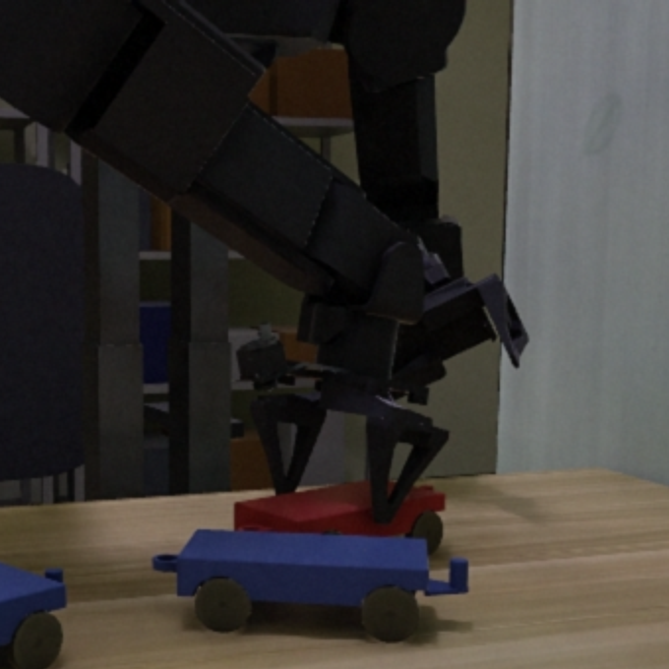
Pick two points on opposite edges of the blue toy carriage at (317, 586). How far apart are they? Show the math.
Real span ~ 17.4 cm
Endpoints: (177, 580), (466, 593)
Span in pixels = sqrt((466 - 177)**2 + (593 - 580)**2) = 289 px
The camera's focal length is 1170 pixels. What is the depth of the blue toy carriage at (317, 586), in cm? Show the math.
Depth = focal length * real span / span in pixels = 1170 * 17.4 / 289 = 70.4 cm
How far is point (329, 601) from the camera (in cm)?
68.9
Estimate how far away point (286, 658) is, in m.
0.659
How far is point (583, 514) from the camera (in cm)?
100.5
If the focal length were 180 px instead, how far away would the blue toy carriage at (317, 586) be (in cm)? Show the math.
Depth = focal length * real span / span in pixels = 180 * 17.4 / 289 = 10.8 cm
